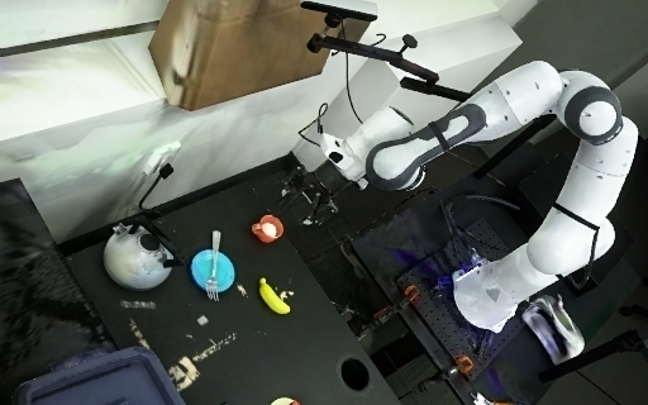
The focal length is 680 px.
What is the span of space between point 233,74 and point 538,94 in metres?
0.743

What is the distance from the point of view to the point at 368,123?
1455mm

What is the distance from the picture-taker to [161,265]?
52.56 inches

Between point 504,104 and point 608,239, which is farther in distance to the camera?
point 608,239

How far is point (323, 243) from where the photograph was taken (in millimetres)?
2674

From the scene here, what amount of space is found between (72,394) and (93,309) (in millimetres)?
174

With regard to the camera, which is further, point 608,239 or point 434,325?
point 434,325

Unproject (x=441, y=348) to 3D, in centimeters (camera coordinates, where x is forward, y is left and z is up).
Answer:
(167.7, -29.0, -36.3)

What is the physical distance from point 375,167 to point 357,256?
16.03 inches

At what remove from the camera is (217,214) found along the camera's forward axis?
155.5 cm

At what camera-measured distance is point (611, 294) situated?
7.099 ft

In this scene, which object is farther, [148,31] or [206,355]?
[148,31]

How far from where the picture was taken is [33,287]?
118.2 cm

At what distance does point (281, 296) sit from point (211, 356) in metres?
0.230

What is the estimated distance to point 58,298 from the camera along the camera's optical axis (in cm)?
119.6

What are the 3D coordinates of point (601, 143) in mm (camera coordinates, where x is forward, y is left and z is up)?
(1340, -550, 117)

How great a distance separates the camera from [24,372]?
43.43 inches
